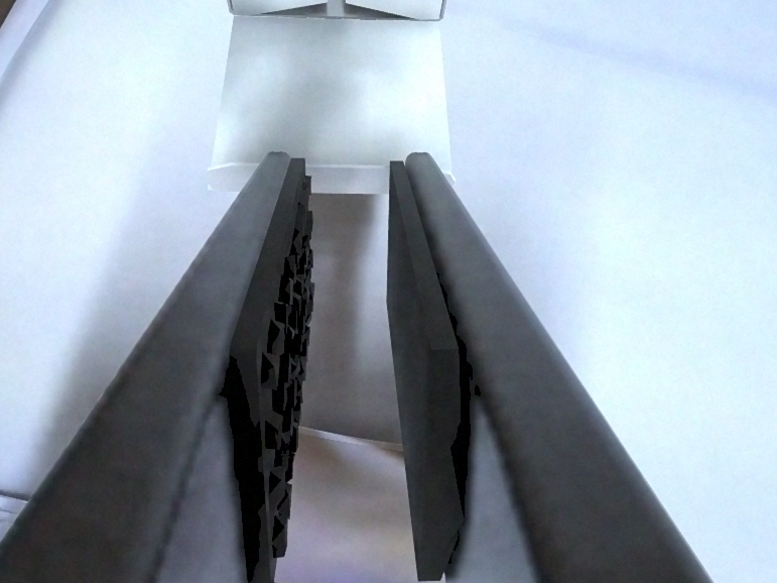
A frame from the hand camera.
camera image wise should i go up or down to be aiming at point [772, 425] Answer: Camera frame says down.
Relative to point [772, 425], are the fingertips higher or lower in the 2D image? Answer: The fingertips are higher in the 2D image.
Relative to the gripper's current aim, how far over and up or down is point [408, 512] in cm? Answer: The move is 1.7 centimetres to the right and 12.0 centimetres down.
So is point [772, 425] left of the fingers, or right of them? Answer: From what I can see, right.
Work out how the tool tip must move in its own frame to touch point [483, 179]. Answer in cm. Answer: Using the gripper's own axes, the move from the fingertips to point [483, 179] is 5.7 centimetres to the right, 4.3 centimetres down and 15.5 centimetres forward.
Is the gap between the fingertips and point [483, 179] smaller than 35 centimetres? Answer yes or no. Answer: yes
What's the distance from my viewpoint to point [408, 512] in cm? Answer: Depth: 18.7 centimetres.
